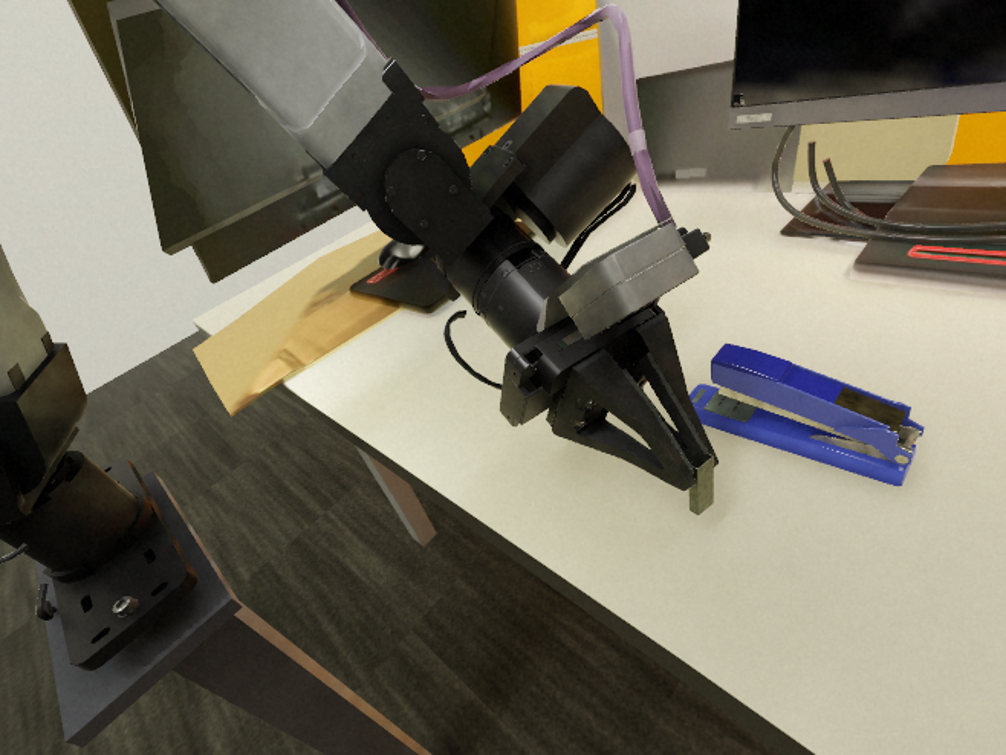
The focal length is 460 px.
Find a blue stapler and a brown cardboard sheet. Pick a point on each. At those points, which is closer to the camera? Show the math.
Blue stapler: at (765, 402), depth ≈ 28.7 cm
Brown cardboard sheet: at (239, 376), depth ≈ 54.9 cm
Comparison: 28.7 < 54.9
Closer to the camera: blue stapler
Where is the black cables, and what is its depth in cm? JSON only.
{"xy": [973, 240], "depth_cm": 36.3}
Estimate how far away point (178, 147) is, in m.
0.39
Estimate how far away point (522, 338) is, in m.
0.26
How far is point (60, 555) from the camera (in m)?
0.29
